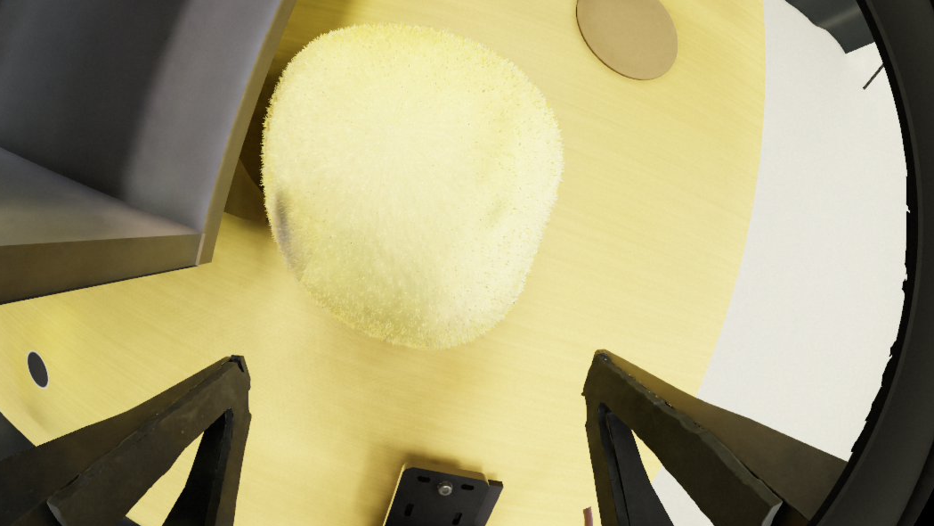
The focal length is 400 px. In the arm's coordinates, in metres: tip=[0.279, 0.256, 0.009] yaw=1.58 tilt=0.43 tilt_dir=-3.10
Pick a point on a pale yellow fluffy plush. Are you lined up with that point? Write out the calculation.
Pale yellow fluffy plush: pixel (453, 205)
Where the gripper would land: (421, 304)
Offset right in the image ≈ 0.015 m
Offset up in the image ≈ 0.047 m
Image right, in the arm's axes = (cos(yaw), sin(yaw)) = (cos(1.58), sin(1.58)) = (-0.009, 1.000)
Image up, in the arm's axes = (-sin(yaw), cos(yaw)) = (-1.000, -0.009)
Move = offset right · image right + offset up · image up = 0.015 · (-0.009, 1.000) + 0.047 · (-1.000, -0.009) = (-0.047, 0.015) m
Goal = tip + move = (0.279, 0.256) + (-0.047, 0.015) = (0.232, 0.271) m
Distance to move = √((-0.047)² + 0.015²) = 0.049 m
Lined up (within 0.02 m)? 0.049 ≥ 0.02, so no
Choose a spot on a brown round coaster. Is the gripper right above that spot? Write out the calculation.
Brown round coaster: pixel (633, 28)
Where the gripper would land: (421, 304)
Offset right in the image ≈ 0.187 m
Offset up in the image ≈ 0.201 m
Image right, in the arm's axes = (cos(yaw), sin(yaw)) = (cos(1.58), sin(1.58)) = (-0.009, 1.000)
Image up, in the arm's axes = (-sin(yaw), cos(yaw)) = (-1.000, -0.009)
Move = offset right · image right + offset up · image up = 0.187 · (-0.009, 1.000) + 0.201 · (-1.000, -0.009) = (-0.203, 0.185) m
Goal = tip + move = (0.279, 0.256) + (-0.203, 0.185) = (0.076, 0.441) m
Distance to move = √((-0.203)² + 0.185²) = 0.275 m
Lined up (within 0.02 m)? 0.275 ≥ 0.02, so no
